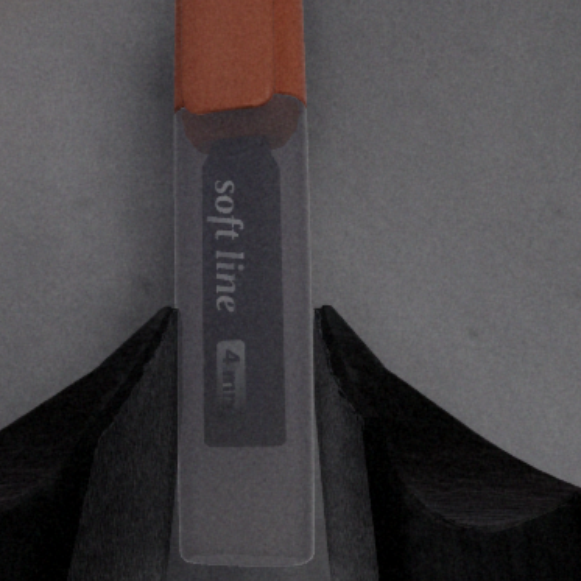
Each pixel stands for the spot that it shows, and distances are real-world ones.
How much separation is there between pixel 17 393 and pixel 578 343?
130 mm

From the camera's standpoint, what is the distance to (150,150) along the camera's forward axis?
190 millimetres

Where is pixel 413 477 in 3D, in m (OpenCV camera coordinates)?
(0.011, 0.017, 0.073)

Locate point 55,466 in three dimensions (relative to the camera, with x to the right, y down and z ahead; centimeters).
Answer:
(-2.3, 1.7, 7.6)

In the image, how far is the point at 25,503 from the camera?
64 mm

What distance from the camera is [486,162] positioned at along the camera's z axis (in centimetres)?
19.1

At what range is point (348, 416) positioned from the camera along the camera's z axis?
3.54 inches

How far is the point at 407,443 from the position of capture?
0.08 meters

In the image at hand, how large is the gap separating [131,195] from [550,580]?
16.4cm

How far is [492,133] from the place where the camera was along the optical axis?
192mm

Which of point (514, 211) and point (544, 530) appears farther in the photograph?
point (514, 211)

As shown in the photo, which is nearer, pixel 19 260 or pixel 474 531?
pixel 474 531

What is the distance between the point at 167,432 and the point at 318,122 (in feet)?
0.30

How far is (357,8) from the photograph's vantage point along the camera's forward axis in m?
0.20

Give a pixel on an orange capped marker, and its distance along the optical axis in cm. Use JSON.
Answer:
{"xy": [223, 455], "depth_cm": 13.2}

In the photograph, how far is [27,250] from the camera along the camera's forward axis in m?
0.19

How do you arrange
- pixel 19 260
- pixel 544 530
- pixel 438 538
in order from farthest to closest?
pixel 19 260 > pixel 438 538 > pixel 544 530

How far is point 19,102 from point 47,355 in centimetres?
6.2
